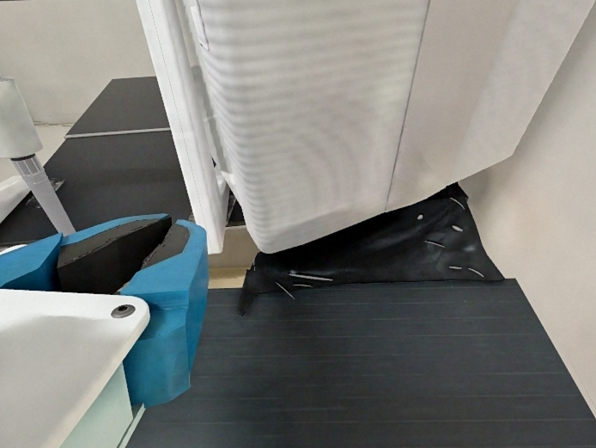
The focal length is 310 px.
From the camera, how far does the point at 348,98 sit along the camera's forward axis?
20.0 cm

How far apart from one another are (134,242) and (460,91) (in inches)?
9.99

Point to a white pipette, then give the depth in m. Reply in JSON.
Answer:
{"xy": [1, 113], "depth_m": 0.237}

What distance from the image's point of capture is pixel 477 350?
0.256 m

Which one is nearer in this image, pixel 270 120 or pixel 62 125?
pixel 270 120

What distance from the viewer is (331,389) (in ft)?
0.793

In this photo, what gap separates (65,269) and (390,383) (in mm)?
230

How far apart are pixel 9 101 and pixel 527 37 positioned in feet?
1.349

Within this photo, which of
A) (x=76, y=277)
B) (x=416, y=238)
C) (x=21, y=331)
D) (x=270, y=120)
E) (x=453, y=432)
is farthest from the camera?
(x=416, y=238)

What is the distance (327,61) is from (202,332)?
0.242m

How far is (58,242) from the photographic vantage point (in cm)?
13.5

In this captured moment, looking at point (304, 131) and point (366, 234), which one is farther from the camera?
point (366, 234)

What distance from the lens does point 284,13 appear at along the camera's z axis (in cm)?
15.3

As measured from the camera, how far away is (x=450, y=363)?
25.0 centimetres

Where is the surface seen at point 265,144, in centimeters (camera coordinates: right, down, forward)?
(-2.1, -5.2, 19.9)

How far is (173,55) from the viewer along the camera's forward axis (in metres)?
0.233

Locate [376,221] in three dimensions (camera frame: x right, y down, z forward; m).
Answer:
(0.094, -0.003, 0.358)

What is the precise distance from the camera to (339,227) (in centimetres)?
28.8
